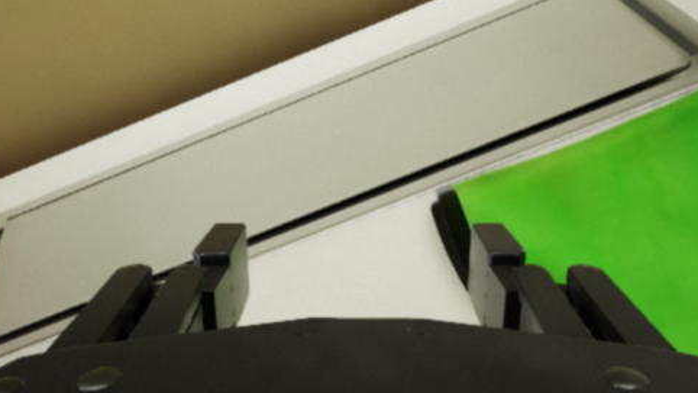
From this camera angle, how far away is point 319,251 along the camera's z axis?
0.311 m

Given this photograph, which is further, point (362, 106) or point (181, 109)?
point (181, 109)

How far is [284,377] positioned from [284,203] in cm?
27.6

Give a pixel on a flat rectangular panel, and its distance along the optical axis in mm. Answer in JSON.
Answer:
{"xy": [665, 18], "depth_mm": 343}

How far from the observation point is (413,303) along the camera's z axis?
0.271 metres

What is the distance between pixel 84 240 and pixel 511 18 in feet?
1.073

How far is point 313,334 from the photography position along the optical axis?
0.074 metres

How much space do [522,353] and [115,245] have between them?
0.339 m

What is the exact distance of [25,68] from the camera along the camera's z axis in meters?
0.441

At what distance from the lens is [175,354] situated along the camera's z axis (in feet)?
0.228

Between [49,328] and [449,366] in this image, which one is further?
[49,328]

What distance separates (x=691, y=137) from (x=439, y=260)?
13.7 cm

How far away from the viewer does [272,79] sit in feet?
1.446

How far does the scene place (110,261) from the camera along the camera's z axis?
0.353 metres

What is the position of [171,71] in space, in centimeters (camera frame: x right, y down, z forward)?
(-14.7, -10.3, 46.9)

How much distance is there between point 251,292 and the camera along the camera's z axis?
30.7 cm

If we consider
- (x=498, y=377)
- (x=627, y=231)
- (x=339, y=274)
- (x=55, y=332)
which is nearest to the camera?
(x=498, y=377)

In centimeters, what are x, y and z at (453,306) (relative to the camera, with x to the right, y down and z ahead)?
(4.9, 5.2, 26.3)
